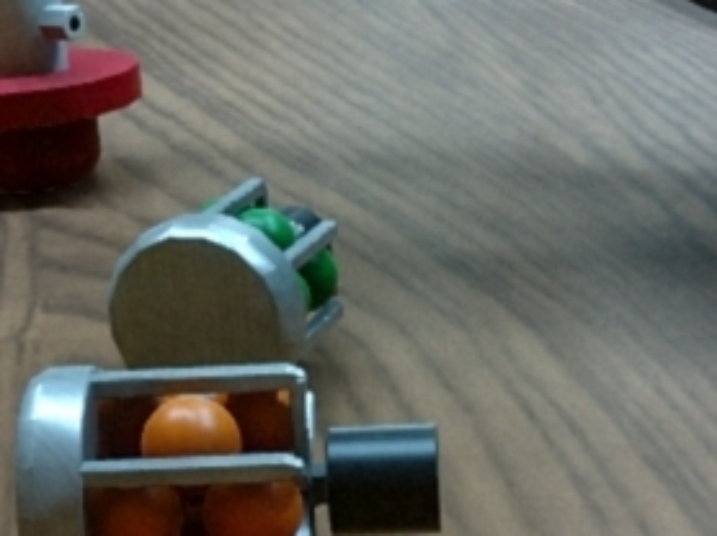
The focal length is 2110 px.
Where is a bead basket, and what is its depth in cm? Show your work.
Position in the image: (168, 472)
Edge pixels: (15, 494), (440, 489)
Apparent span = √((440 - 15)² + (494 - 489)²) = 425 px
Physical span ≈ 4.9 cm
Distance = focal length × physical span / apparent span = 2110 × 4.9 / 425 = 24.3 cm
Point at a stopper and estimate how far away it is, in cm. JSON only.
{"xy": [37, 94], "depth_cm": 45.2}
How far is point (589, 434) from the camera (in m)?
0.302
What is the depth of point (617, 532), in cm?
26.8
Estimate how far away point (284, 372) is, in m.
0.244
